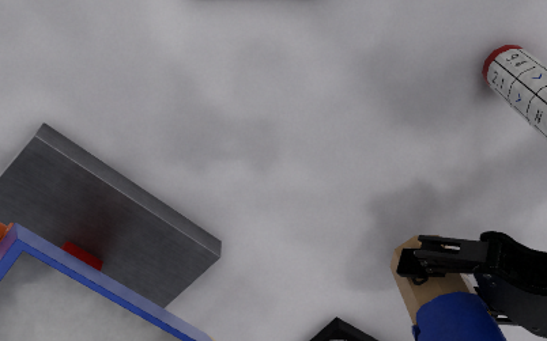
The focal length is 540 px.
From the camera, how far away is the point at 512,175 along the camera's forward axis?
1.277 feet

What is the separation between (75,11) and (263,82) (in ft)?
0.39

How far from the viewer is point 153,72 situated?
32.9 centimetres

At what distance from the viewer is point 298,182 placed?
38.0 cm

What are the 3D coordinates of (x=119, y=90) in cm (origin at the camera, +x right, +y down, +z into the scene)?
(-9.7, -5.1, 33.4)

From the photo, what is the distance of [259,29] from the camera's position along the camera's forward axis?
12.54 inches

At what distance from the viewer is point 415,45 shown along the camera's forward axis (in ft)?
1.08

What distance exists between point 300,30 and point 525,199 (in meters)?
0.22

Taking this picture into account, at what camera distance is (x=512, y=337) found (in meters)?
0.48

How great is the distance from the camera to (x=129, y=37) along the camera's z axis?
31.6 centimetres

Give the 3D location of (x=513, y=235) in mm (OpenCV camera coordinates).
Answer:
(184, 49, 419)

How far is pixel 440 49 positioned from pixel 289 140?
113mm

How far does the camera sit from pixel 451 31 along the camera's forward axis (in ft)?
1.07

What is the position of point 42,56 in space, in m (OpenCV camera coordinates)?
(-0.139, -0.069, 0.319)

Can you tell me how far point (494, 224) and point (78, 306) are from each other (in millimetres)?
299

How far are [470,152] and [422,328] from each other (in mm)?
124

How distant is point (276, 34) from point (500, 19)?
13.8 cm

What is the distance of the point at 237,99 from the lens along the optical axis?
343mm
